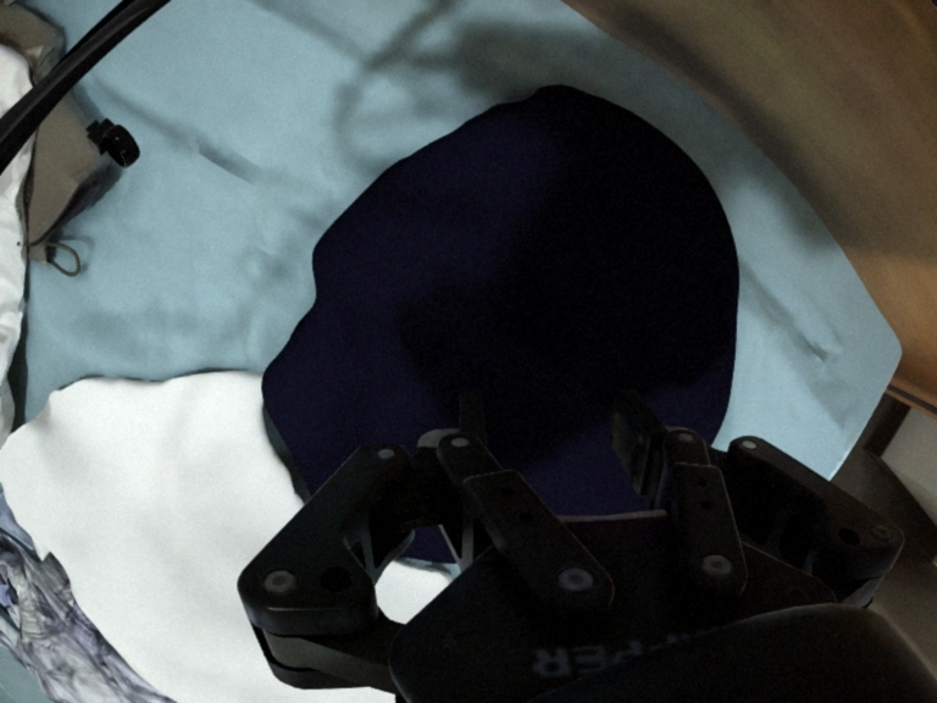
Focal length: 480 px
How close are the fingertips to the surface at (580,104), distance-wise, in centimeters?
approx. 14.1 centimeters
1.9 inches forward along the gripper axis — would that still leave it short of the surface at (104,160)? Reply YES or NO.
YES
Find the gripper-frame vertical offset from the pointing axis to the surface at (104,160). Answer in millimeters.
117 millimeters up
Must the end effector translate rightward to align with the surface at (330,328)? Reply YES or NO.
NO
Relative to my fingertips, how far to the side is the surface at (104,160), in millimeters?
247 millimeters left
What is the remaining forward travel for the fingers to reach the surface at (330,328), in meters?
approx. 0.064 meters
